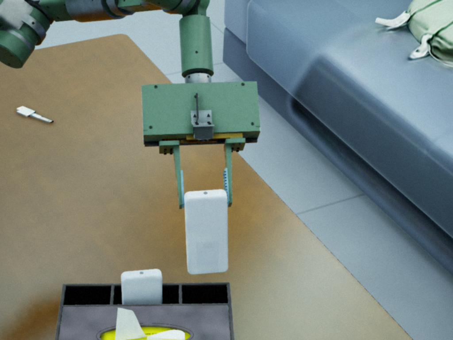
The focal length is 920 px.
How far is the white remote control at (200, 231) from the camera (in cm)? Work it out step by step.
True size ≈ 5.5 cm
Edges: (185, 232), (227, 231)
Apparent size = √((227 - 185)² + (232 - 231)²) = 42 px
Depth = focal length × true size / apparent size = 920 × 5.5 / 42 = 120.5 cm
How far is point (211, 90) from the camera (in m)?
1.22
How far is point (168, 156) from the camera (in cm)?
172.8
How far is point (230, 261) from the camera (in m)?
1.48
